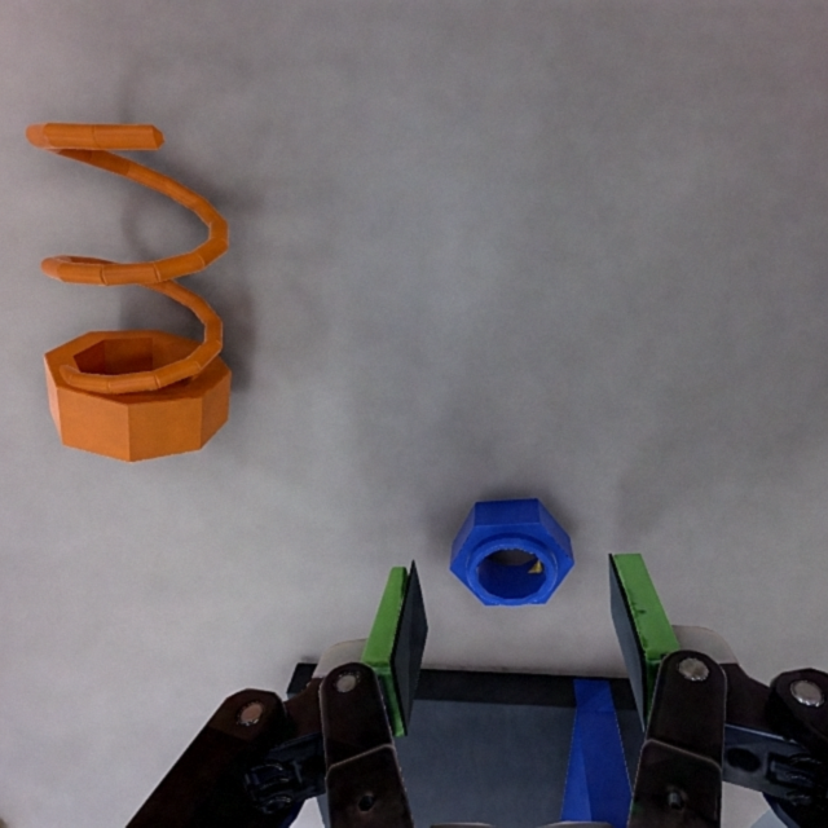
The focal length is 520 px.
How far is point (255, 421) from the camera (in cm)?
15.7
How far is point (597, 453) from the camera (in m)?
0.155
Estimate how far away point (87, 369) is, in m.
0.129
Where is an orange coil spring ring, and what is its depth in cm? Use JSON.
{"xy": [172, 392], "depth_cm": 12.2}
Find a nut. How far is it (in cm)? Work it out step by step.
Pixel: (487, 522)
Opposite edges: (450, 556), (571, 549)
Apparent span = √((571 − 450)² + (556 − 549)²) = 121 px
Physical span ≈ 3.8 cm
Depth = focal length × physical span ÷ apparent span = 520 × 3.8 ÷ 121 = 16.3 cm
